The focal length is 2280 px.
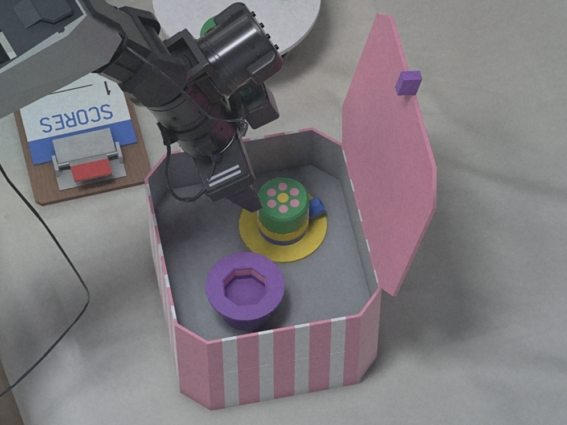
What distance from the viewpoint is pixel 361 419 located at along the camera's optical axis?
7.387ft

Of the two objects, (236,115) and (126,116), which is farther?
(126,116)

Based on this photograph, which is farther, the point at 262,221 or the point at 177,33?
the point at 262,221

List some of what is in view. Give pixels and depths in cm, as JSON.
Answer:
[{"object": "green hat", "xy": [282, 214], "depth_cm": 222.8}, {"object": "clipboard", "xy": [105, 163], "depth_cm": 237.1}]

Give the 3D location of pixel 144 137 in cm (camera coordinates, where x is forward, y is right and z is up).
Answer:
(242.8, -14.8, 8.0)

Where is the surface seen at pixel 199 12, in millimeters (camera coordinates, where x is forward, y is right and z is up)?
(2414, -89, 212)

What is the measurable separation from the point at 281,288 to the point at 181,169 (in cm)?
17.7

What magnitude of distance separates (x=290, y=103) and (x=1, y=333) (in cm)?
39.7

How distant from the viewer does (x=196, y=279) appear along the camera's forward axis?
224.9 cm

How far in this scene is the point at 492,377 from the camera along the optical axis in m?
2.276

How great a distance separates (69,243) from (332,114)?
31.8 cm

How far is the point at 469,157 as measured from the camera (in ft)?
7.921

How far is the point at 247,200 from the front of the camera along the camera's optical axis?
2134 millimetres

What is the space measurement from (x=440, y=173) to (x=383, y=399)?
10.83 inches

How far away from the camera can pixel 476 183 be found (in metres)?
2.397

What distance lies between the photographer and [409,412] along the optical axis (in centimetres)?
225.6

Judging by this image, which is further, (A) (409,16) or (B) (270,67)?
(A) (409,16)

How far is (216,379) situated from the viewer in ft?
7.223
